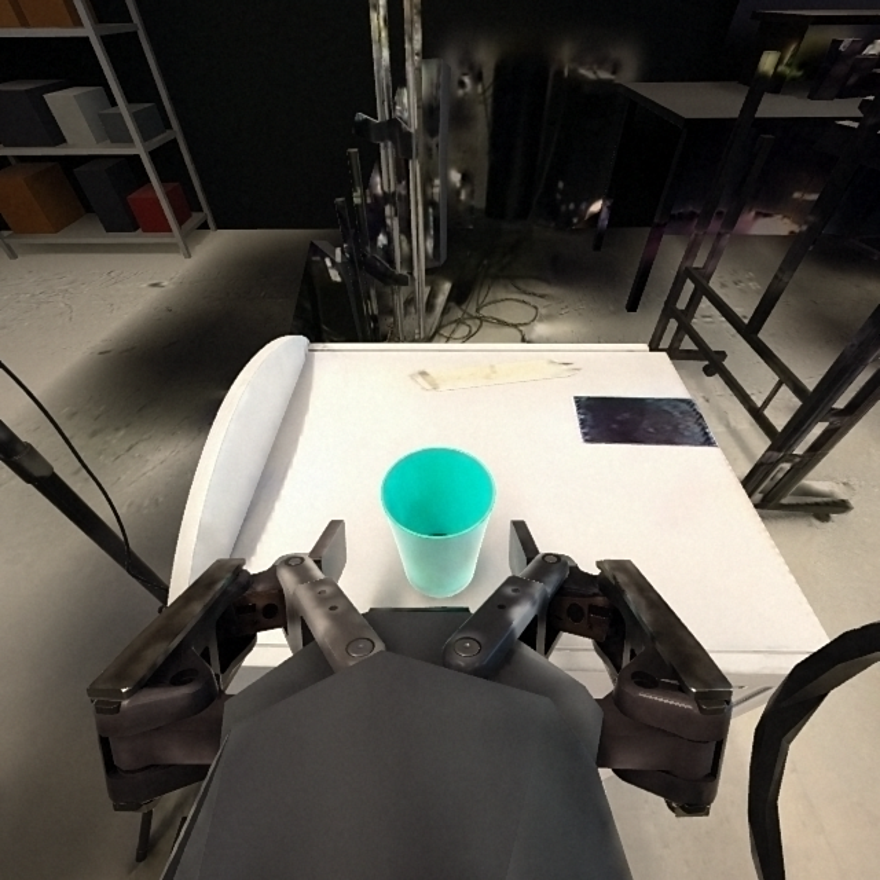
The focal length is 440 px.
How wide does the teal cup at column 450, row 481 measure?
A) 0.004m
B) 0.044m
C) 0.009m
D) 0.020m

B

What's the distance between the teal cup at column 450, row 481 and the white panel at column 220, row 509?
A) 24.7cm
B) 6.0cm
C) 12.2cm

C

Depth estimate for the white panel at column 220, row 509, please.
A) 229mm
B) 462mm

A

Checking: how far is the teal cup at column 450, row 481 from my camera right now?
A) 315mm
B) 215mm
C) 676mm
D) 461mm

B

